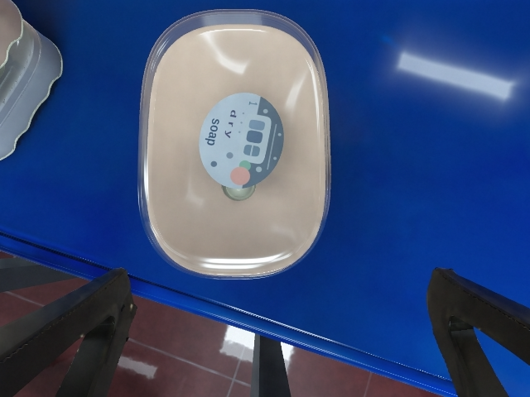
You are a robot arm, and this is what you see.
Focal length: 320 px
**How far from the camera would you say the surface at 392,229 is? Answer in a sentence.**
I'd say 11.5 inches.

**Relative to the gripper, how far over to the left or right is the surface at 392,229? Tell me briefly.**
Around 4.4 inches to the right.

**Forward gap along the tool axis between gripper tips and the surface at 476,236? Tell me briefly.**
Still 6.6 inches.

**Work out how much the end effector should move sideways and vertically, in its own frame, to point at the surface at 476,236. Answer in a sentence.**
The gripper should go 7.4 inches to the right and 3.8 inches down.

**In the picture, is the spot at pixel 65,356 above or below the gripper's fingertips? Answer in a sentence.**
In the picture, the spot at pixel 65,356 is below the gripper's fingertips.

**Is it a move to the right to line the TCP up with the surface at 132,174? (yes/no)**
no

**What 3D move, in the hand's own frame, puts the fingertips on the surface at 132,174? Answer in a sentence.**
In the end effector's own frame, reaching the surface at 132,174 takes a move of 5.0 inches to the left, 1.9 inches down and 7.8 inches forward.

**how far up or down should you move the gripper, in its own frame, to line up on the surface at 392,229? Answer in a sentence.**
The TCP, moving up or down in gripper coordinates to center on the surface at 392,229, needs to go 3.6 inches down.

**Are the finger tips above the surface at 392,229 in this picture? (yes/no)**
No.

